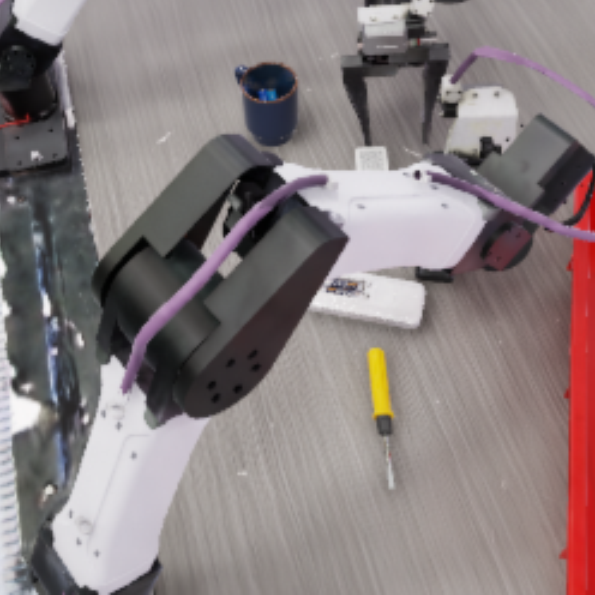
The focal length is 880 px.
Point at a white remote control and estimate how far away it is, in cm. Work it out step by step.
Pixel: (409, 303)
Endpoints: (363, 318), (371, 273)
Size in pixels = sqrt((371 - 363)^2 + (318 - 273)^2) = 46 px
Physical size: about 4.8 cm
Distance from the camera = focal length * physical size / size in pixels = 880 * 4.8 / 46 = 91.8 cm
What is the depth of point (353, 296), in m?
0.879
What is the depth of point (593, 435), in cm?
80.0
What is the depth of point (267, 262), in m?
0.433
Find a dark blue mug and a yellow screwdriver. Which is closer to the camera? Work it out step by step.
Dark blue mug: at (279, 121), depth: about 98.1 cm
Yellow screwdriver: at (377, 377), depth: about 83.0 cm
Compare the depths: 83.0 < 98.1
Closer to the camera: yellow screwdriver
